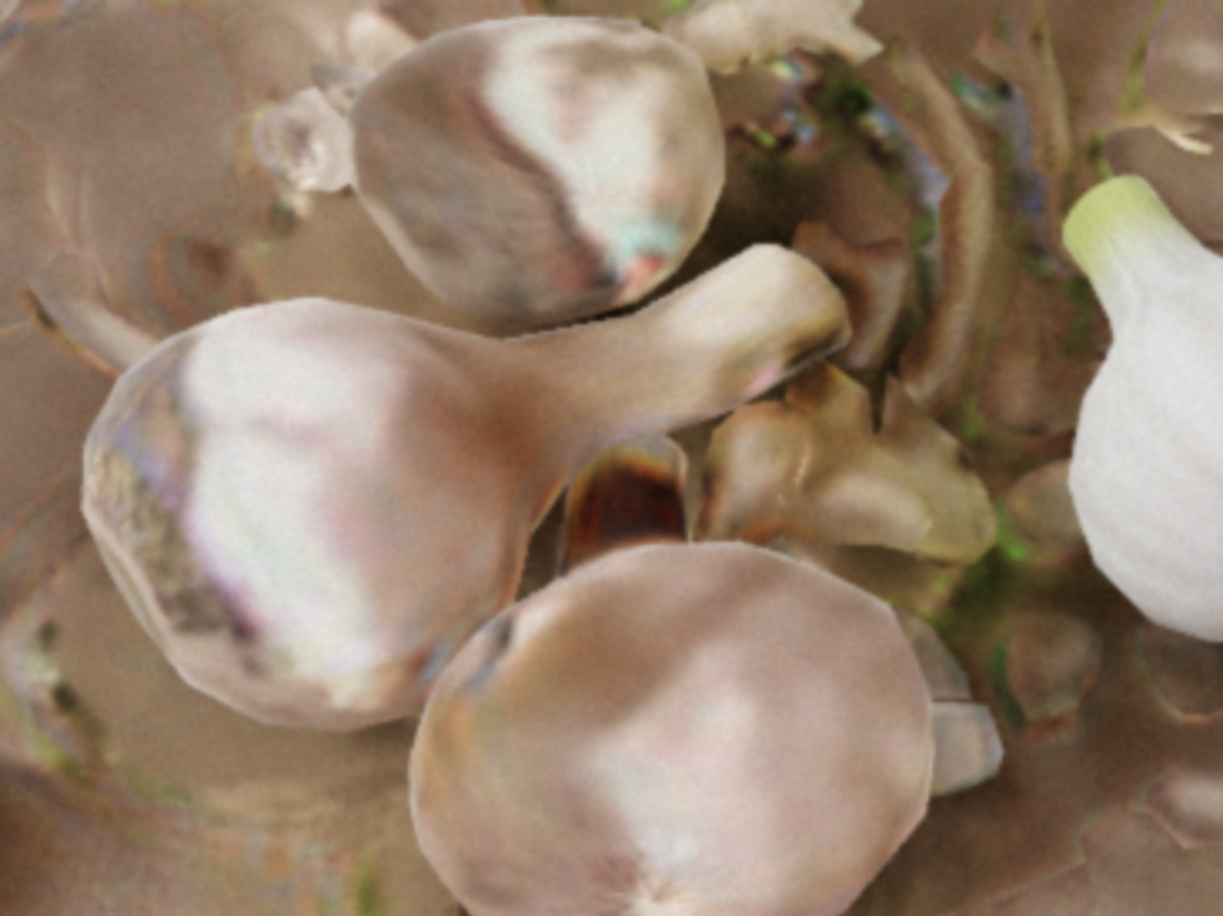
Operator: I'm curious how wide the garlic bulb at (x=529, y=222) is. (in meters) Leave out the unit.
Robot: 0.047
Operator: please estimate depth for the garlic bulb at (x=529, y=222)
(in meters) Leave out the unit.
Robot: 0.325
